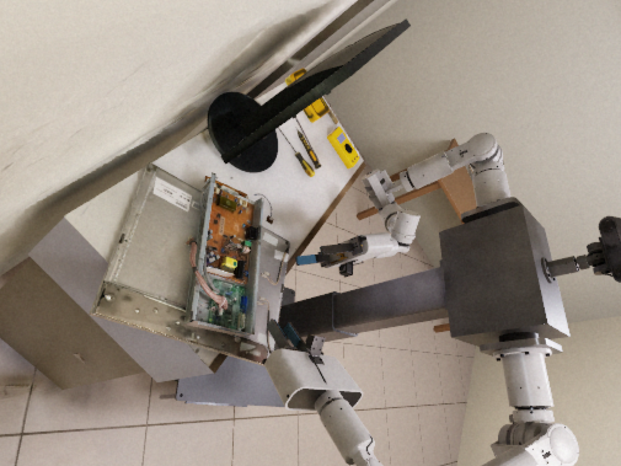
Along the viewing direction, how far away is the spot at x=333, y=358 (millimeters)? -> Approx. 728 mm.
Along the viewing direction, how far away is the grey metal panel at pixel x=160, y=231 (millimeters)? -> Approx. 750 mm.
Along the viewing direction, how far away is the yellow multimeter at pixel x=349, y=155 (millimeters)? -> Approx. 1290 mm.
